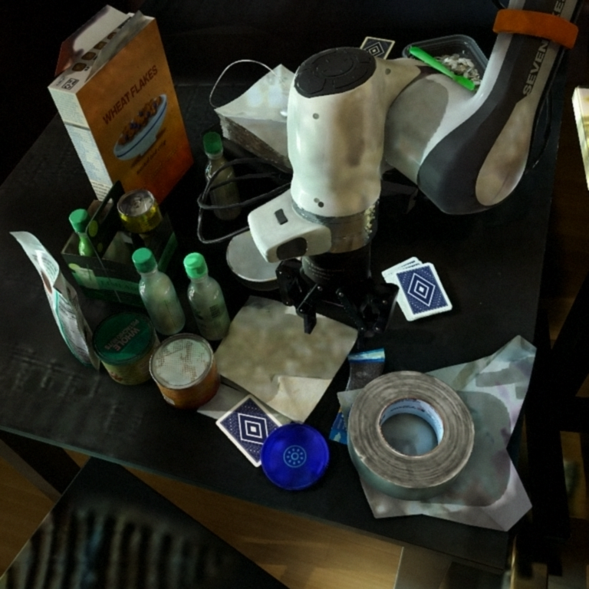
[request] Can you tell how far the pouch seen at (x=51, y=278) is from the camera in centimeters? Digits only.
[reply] 85.6
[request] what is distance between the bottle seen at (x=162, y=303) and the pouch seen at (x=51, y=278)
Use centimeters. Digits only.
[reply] 15.0
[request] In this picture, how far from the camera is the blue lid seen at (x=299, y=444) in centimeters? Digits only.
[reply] 84.5
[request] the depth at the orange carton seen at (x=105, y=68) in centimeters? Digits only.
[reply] 89.4
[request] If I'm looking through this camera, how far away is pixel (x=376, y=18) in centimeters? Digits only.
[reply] 141.5
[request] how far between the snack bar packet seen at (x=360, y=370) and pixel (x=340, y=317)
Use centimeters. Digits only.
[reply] 10.1
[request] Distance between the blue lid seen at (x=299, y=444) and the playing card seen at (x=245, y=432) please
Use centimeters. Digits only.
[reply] 7.6
